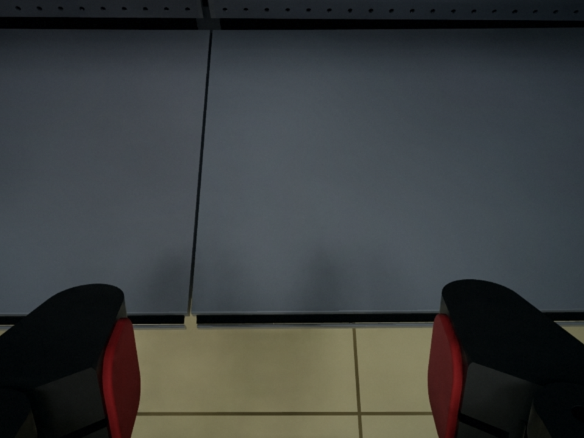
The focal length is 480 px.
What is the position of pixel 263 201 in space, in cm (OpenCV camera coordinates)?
(-2.9, -1.8, 47.9)

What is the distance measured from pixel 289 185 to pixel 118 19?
31.5 centimetres

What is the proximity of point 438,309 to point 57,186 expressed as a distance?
390 mm

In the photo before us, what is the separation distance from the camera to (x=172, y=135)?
511 millimetres

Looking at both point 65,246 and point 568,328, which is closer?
point 65,246

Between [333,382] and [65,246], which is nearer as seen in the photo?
[65,246]

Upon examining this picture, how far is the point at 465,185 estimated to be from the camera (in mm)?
492

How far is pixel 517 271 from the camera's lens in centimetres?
45.3

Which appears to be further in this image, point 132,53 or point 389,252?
point 132,53

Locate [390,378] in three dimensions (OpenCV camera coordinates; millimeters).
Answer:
(116, 187, 563)

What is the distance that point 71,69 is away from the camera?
0.548m

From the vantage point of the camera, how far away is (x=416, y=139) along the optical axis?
0.516 m

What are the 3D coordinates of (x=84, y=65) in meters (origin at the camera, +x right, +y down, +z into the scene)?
(-0.239, -0.177, 0.550)

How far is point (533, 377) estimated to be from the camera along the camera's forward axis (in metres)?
0.119

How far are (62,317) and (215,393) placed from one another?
17.34 inches

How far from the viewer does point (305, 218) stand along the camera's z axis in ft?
1.548

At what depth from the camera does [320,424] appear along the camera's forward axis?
53.9 centimetres

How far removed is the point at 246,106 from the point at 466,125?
24.3 cm

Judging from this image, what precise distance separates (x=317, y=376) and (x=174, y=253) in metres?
0.234

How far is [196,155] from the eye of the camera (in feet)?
1.642

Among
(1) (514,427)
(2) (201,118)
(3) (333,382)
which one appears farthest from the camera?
(3) (333,382)

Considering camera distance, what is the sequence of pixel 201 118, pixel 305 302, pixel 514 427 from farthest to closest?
1. pixel 201 118
2. pixel 305 302
3. pixel 514 427

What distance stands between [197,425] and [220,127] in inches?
13.09
